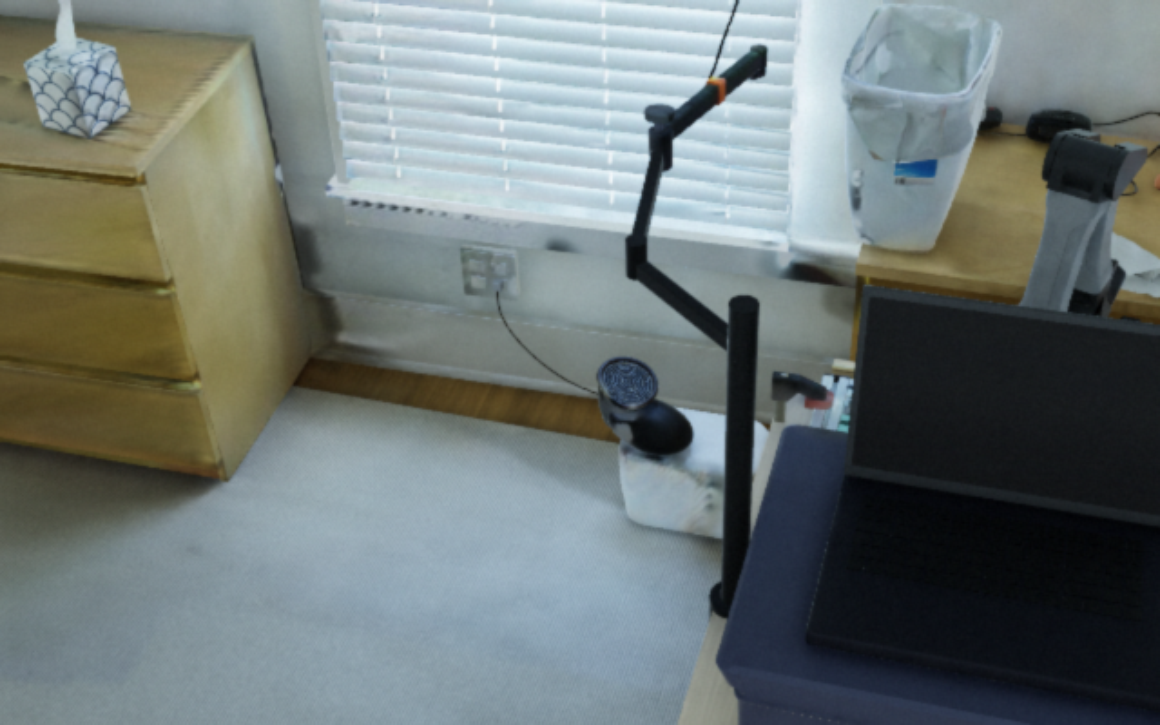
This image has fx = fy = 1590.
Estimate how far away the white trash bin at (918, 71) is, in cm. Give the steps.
True size: about 37.2 cm
Opposite edges: (870, 244), (934, 7)
Size in pixels = sqrt((934 - 870)^2 + (244 - 7)^2) = 245 px
Distance from the camera = focal length * true size / size in pixels = 1590 * 37.2 / 245 = 241.4 cm
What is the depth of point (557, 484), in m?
3.15
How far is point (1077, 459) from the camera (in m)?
1.69
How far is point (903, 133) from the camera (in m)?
2.23
